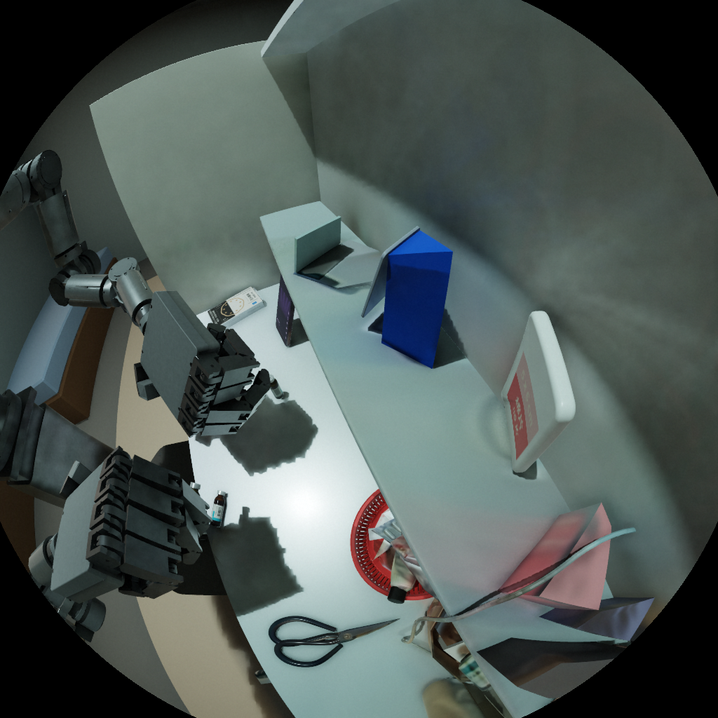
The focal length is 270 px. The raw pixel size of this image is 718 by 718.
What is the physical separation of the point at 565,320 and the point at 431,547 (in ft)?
0.647

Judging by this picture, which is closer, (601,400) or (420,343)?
(601,400)

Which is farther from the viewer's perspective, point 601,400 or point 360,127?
point 360,127

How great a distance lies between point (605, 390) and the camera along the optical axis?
0.424 ft

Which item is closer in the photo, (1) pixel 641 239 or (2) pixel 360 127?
(1) pixel 641 239

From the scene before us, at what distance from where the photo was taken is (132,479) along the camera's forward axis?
161 millimetres

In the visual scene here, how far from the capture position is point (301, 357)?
0.539 meters

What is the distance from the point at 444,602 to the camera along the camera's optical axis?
0.143m

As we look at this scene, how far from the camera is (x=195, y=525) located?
221 millimetres

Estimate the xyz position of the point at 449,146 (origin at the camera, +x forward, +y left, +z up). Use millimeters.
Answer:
(175, -77, 182)

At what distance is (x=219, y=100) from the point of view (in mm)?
289

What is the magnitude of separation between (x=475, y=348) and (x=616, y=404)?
0.157 meters

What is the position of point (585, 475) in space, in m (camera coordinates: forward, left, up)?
(0.156, -0.189, -0.098)

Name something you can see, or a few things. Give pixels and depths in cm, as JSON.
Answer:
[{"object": "black scissors", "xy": [343, 634], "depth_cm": 23.9}, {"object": "grey-beige cable", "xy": [414, 630], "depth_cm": 18.1}, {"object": "blue sign stand", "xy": [423, 275], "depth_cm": 20.9}]

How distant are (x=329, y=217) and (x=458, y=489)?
0.512 metres

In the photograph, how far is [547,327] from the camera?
143 mm

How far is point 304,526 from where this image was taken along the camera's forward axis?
0.351 m

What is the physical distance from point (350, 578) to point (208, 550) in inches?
24.66
